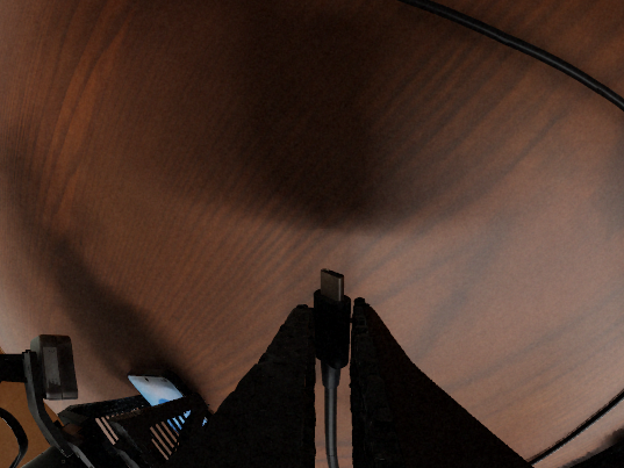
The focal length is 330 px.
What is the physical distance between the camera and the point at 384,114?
106 mm

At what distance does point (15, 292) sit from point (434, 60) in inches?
19.81

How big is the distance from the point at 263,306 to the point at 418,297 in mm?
74

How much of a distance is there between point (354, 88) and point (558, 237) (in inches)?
3.69

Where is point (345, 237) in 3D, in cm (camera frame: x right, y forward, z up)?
(1.3, 13.1, -0.1)

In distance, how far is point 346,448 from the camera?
19.8cm

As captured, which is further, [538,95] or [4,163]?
[4,163]

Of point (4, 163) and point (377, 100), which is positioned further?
point (4, 163)

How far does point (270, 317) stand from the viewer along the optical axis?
0.532ft

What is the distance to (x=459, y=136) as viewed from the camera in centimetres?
10.1

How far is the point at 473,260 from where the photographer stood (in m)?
0.118

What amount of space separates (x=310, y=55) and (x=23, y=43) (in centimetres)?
22.1

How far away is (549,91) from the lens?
0.084m

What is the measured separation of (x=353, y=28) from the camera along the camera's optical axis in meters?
0.097

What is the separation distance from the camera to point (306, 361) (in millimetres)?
64

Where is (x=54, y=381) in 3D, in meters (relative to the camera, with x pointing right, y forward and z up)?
(-0.154, 0.145, -0.090)

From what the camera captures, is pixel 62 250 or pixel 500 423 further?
pixel 62 250
